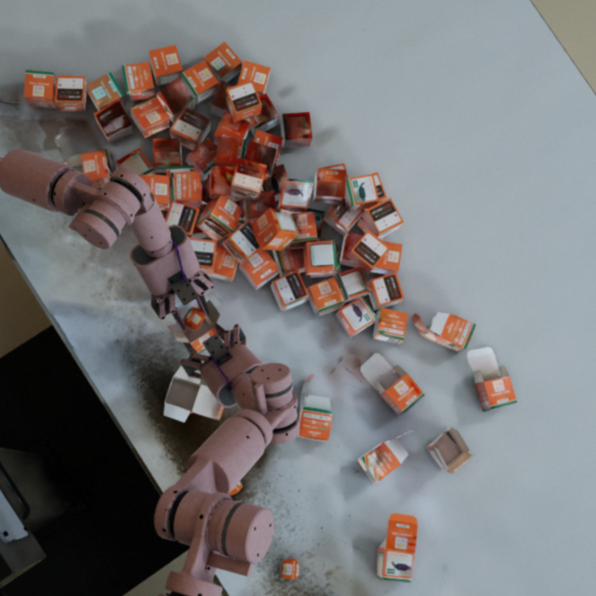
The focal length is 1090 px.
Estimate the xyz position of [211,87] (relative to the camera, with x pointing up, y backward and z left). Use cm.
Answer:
(36.7, -190.5, 15.1)

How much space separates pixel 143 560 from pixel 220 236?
2.735 ft

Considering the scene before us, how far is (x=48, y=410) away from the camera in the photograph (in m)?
2.350

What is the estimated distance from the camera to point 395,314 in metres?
1.861

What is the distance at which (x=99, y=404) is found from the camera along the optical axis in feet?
7.747

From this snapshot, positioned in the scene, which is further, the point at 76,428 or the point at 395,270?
the point at 76,428

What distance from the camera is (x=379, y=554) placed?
1.821 meters

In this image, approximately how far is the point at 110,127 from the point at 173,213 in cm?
20.3

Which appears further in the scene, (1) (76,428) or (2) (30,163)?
(1) (76,428)

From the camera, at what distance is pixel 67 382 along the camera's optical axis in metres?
2.363

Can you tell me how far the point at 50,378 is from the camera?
236.2 cm

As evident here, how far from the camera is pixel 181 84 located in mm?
1896

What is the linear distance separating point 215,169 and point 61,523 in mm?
911

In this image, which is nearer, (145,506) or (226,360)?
(226,360)

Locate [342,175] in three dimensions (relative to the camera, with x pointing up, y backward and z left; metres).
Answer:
(0.207, -1.844, -0.075)

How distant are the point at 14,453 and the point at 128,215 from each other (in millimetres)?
715

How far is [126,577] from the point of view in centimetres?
230.7
